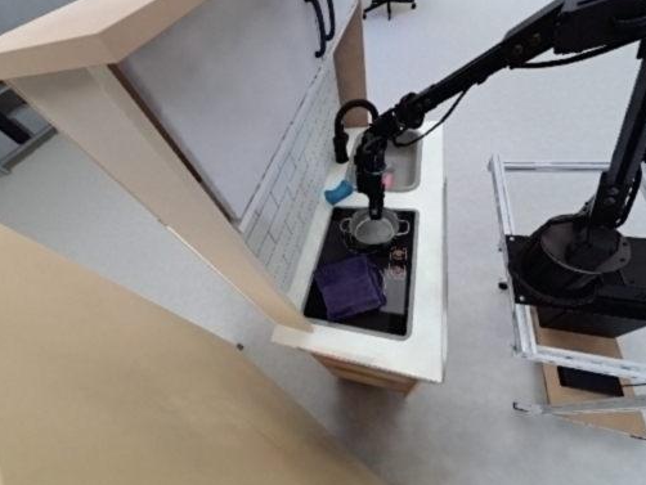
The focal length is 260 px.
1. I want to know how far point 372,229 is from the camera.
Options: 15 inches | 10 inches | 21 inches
21 inches
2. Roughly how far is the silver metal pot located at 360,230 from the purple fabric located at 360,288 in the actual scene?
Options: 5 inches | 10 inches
5 inches
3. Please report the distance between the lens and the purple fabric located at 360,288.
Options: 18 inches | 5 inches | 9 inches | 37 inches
18 inches
